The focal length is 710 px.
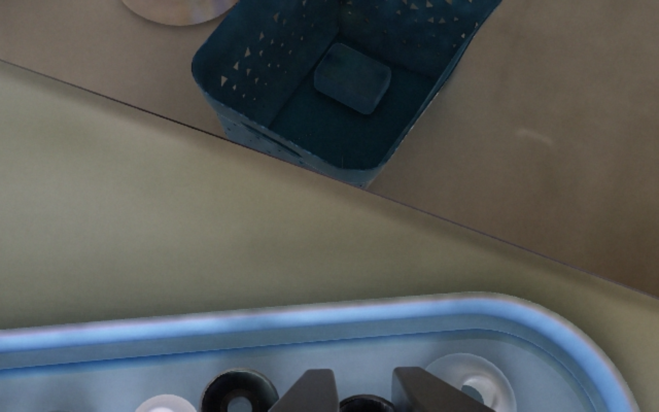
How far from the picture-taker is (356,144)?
1.036 m

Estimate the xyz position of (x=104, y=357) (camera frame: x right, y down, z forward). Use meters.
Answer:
(-0.043, 0.029, 0.136)

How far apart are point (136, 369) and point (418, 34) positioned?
3.151ft

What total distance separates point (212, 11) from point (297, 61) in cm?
17.3

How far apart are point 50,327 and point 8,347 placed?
1.1 cm

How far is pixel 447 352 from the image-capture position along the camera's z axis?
0.135 meters

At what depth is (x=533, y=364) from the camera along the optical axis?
0.135m

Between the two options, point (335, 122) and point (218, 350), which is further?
point (335, 122)

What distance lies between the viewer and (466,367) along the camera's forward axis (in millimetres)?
127

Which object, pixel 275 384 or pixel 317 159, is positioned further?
pixel 317 159

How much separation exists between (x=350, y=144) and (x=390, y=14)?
19.6 cm

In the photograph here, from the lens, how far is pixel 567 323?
135mm

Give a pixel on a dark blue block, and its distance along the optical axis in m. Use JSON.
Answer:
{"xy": [339, 74], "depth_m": 1.024}

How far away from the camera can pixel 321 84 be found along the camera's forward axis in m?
1.042

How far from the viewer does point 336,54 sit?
103.9cm

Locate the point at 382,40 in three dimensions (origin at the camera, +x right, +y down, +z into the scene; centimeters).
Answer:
(8.0, -25.0, 107.4)

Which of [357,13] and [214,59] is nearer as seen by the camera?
[214,59]

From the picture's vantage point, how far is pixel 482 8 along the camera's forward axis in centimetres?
94.7
